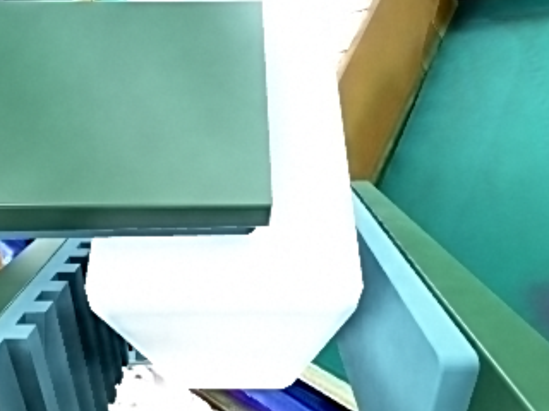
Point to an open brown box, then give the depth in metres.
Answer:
(398, 12), 0.286 metres

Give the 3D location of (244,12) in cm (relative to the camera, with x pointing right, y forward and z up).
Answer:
(-0.4, 4.5, 1.8)

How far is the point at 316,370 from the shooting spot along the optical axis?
0.934 feet

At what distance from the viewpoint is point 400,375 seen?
0.043m

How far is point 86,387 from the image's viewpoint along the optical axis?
0.150 ft

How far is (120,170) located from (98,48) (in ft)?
0.046

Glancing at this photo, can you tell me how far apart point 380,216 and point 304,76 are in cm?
2.3

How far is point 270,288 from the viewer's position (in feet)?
0.123

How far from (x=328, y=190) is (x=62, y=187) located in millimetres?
24

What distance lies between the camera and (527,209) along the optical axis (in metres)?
0.256

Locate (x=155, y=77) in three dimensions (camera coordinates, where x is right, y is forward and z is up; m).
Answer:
(-0.011, 0.040, 0.011)

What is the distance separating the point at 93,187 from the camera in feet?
0.108

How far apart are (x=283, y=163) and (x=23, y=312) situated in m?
0.029

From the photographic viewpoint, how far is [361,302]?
0.188 feet

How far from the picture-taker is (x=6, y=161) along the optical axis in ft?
0.109
